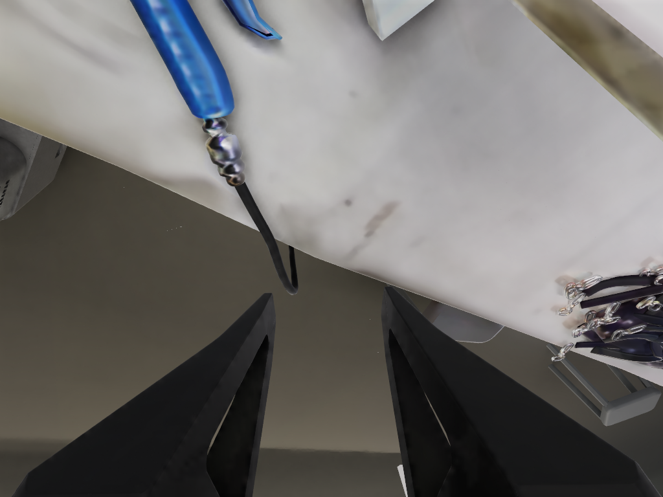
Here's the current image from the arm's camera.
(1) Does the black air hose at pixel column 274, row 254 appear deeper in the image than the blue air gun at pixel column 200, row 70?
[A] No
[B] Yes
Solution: B
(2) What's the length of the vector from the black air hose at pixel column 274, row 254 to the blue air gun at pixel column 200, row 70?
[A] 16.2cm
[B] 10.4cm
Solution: A
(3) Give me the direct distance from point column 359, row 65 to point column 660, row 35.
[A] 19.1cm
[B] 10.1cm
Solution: A
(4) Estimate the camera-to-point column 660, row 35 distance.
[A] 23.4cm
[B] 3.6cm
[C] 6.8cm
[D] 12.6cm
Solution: C
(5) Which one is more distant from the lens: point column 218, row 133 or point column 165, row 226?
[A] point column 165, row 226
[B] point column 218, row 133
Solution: A
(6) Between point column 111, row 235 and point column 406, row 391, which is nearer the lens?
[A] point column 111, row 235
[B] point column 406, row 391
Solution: B
